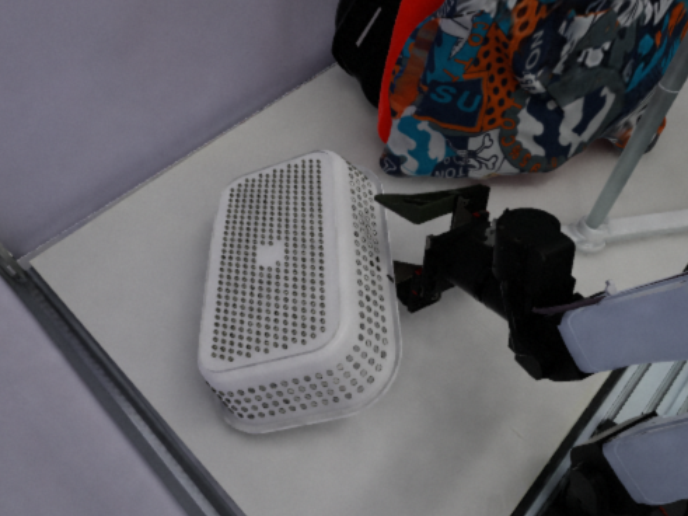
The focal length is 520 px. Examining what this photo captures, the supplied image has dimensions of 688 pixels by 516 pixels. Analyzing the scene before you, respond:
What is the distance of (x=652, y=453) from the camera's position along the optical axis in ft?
1.348

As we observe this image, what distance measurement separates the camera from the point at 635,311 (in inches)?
15.05

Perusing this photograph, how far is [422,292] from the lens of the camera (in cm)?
60.8

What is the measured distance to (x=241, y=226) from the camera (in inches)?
26.13

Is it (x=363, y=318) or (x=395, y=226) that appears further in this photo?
(x=395, y=226)

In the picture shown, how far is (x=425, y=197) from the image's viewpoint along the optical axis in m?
0.609

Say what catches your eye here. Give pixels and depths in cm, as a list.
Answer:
- white plastic basket (276, 220): 65.2 cm

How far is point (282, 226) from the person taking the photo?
0.643 m

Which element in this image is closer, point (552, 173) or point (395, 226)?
point (395, 226)

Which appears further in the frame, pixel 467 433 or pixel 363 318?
pixel 467 433

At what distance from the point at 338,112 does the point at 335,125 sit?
0.035 m

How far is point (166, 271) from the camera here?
750 mm

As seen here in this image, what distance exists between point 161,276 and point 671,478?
2.074ft

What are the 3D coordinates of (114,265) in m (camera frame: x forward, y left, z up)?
(0.754, 0.342, -0.011)

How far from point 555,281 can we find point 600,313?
72mm

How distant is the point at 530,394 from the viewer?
0.651 metres

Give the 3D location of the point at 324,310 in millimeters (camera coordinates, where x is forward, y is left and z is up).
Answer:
(551, 22, -56)

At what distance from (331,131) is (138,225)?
1.217 feet
